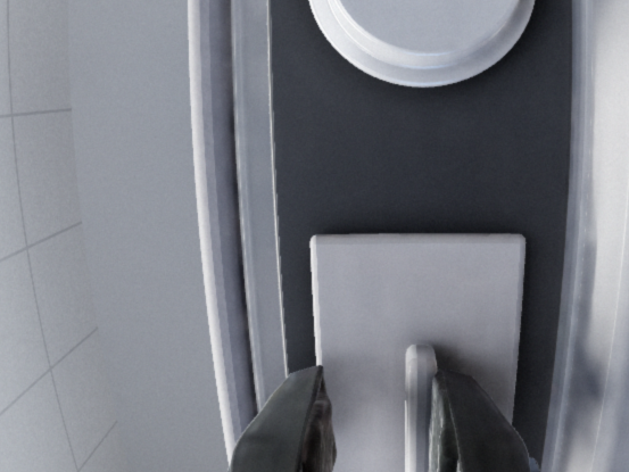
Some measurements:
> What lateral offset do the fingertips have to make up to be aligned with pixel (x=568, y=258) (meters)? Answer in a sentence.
The left/right gap between the gripper fingers and pixel (x=568, y=258) measures 0.046 m right.
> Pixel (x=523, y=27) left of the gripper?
no
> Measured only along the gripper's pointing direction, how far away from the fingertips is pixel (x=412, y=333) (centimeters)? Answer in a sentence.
Along the tool axis, pixel (x=412, y=333) sits beyond the tool tip by 0.6 cm.
